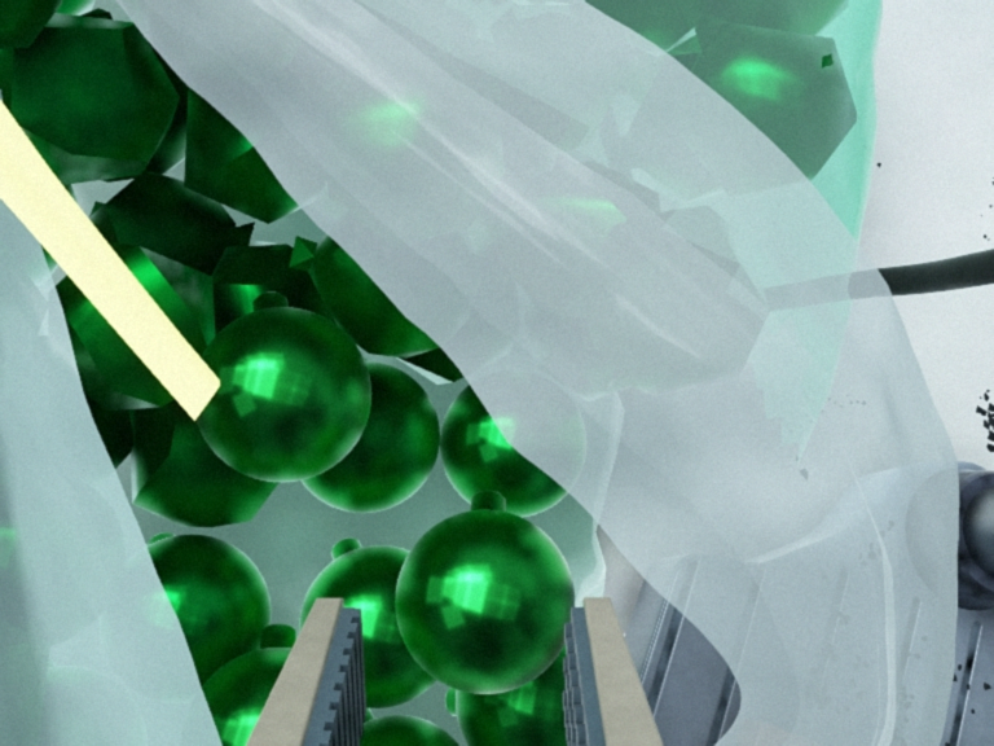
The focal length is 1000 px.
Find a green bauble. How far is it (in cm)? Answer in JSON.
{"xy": [480, 593], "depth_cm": 19.6}
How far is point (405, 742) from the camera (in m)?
0.227
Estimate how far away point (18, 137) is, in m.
0.104
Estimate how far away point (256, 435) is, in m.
0.203
